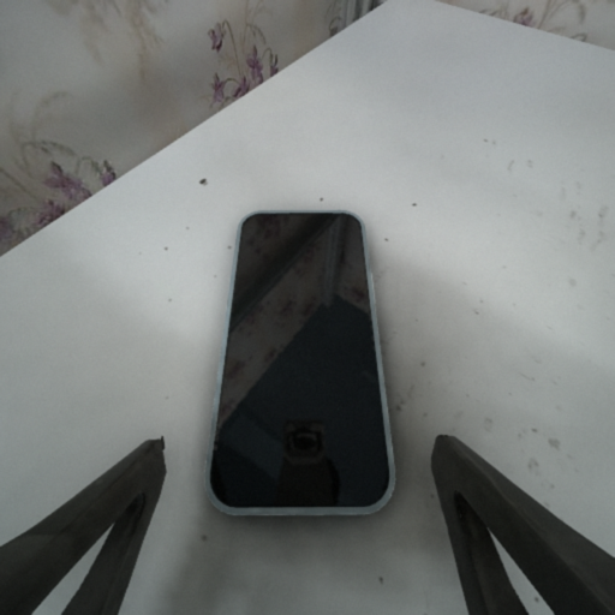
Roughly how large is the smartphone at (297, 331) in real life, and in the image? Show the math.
Actual span ≈ 14.2 cm
Edges: (296, 214), (300, 506)
Apparent span = √((300 − 296)² + (506 − 214)²) = 292 px
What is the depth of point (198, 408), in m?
0.129
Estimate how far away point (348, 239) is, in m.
0.159
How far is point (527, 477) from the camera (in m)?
0.117
